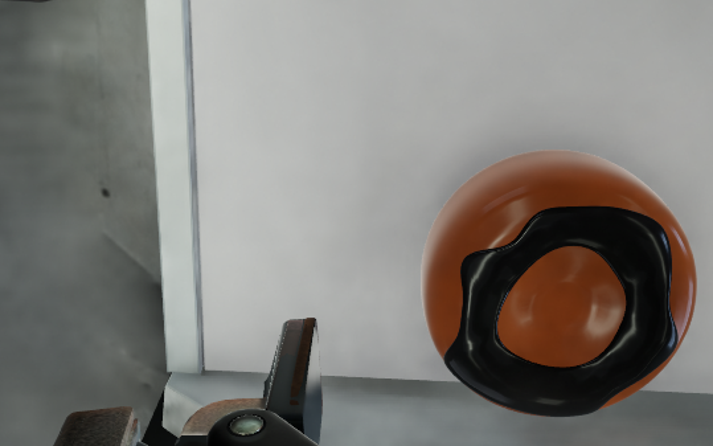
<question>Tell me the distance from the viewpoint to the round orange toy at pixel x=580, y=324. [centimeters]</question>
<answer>Close to 17.4 cm.</answer>
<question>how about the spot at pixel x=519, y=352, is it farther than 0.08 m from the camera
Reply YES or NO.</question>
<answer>YES</answer>
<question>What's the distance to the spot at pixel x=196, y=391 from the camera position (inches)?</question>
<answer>About 7.9 in from the camera.</answer>
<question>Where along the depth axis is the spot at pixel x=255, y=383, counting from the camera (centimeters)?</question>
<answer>Roughly 20.7 cm from the viewpoint.</answer>
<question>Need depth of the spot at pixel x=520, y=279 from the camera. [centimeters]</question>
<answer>The camera is 16.9 cm from the spot at pixel x=520, y=279.</answer>
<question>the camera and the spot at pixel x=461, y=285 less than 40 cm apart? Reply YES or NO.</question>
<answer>YES</answer>
